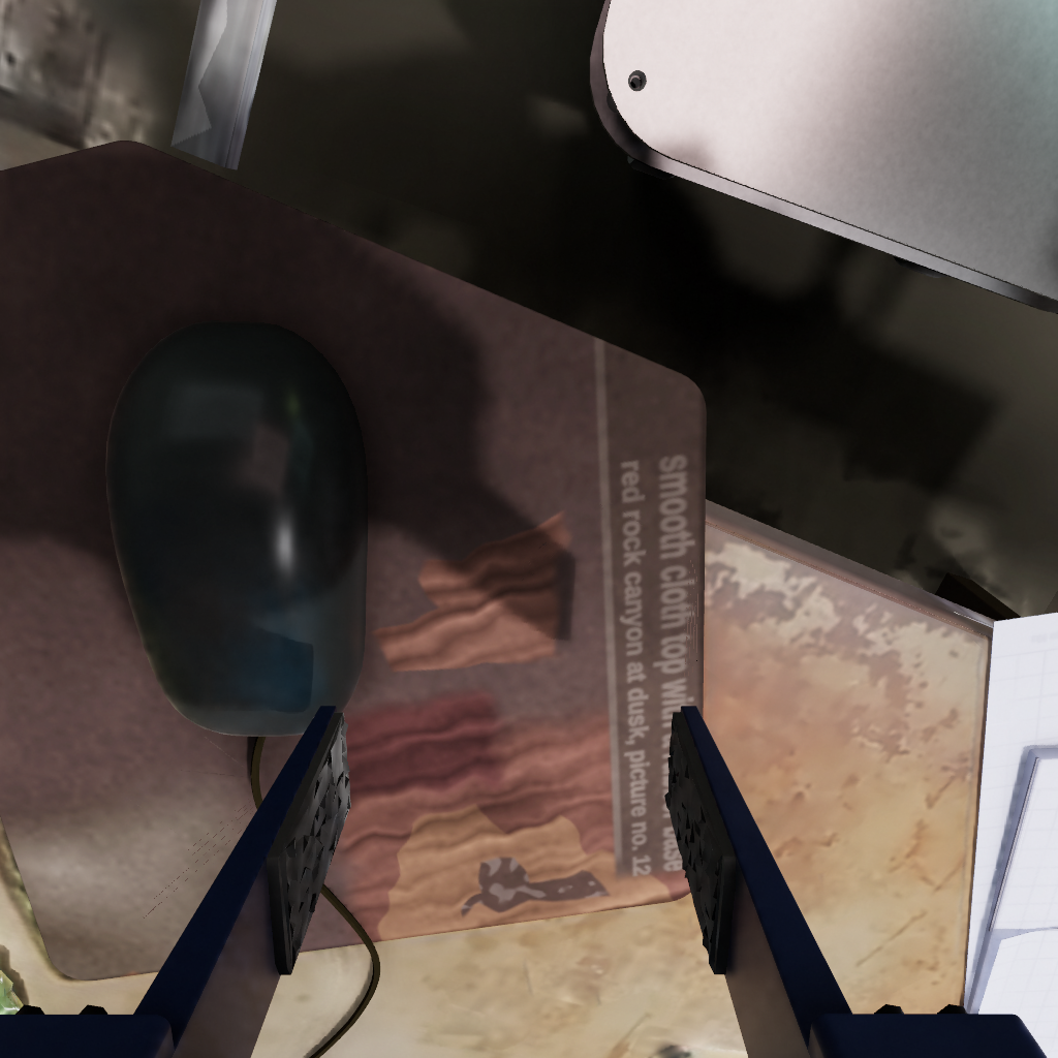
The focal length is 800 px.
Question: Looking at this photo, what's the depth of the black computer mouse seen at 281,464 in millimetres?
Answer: 178 mm

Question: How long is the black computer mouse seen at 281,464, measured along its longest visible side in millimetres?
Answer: 108 mm

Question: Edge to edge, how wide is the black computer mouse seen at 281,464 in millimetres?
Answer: 59 mm

